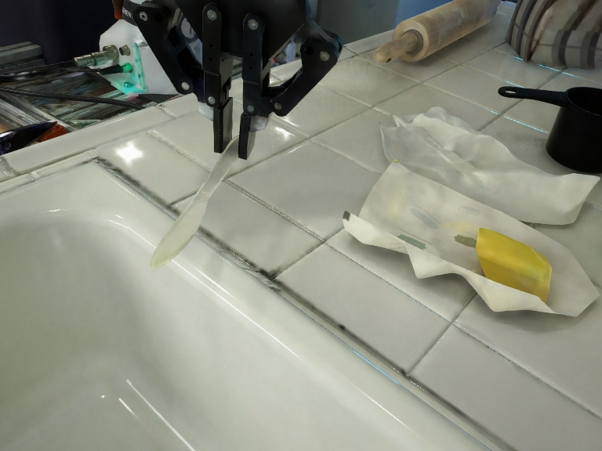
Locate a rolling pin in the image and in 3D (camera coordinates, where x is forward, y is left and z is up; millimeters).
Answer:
(455, 22), at (696, -225, 297)

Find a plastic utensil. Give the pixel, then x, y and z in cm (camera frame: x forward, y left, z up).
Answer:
(183, 232), at (28.5, 6.9, -0.4)

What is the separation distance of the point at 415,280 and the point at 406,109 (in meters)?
0.282

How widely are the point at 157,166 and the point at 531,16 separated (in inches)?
23.83

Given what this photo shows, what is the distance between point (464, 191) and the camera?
16.44 inches

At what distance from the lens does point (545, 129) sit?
0.546m

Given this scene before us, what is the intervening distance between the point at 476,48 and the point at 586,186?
0.430 metres

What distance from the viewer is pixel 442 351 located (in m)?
0.292

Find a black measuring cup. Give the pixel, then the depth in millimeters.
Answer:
(574, 140), 459 millimeters

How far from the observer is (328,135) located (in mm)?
493

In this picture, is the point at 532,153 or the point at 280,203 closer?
the point at 280,203

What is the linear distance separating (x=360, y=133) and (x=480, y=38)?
43.3cm

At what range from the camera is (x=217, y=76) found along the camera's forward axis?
1.033 feet

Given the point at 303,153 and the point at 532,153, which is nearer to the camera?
the point at 303,153

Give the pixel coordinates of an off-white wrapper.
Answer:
(432,249)

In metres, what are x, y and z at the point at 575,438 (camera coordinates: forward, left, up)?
(0.254, -0.148, -0.115)

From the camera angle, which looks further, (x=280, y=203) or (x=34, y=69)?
(x=34, y=69)

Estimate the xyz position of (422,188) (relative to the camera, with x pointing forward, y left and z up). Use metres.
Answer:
(0.400, -0.101, 0.031)

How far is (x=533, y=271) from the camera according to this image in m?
0.309

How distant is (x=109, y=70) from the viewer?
2.631ft

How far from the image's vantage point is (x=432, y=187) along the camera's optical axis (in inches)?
15.75
